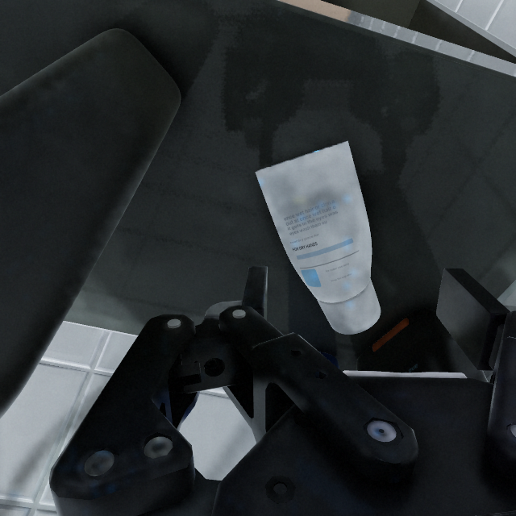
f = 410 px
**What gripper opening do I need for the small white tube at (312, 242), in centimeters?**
4.2 cm

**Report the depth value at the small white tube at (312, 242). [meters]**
0.193 m

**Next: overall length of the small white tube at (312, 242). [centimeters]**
7.0 cm

